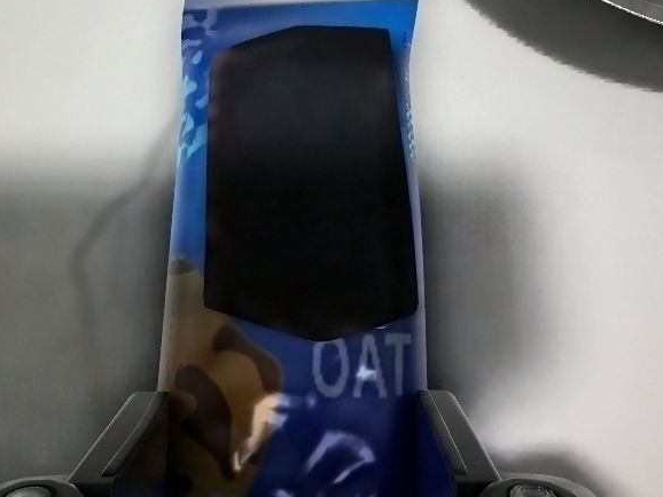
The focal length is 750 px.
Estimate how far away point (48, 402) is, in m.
0.137
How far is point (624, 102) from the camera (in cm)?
15.8
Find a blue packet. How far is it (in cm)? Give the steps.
Position in the image: (326, 196)
Endpoints: (170, 229), (420, 229)
Span in pixels = 420 − 170 = 250 px
Physical span ≈ 4.5 cm
Distance = focal length × physical span ÷ span in pixels = 750 × 4.5 ÷ 250 = 13.5 cm
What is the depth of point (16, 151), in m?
0.154
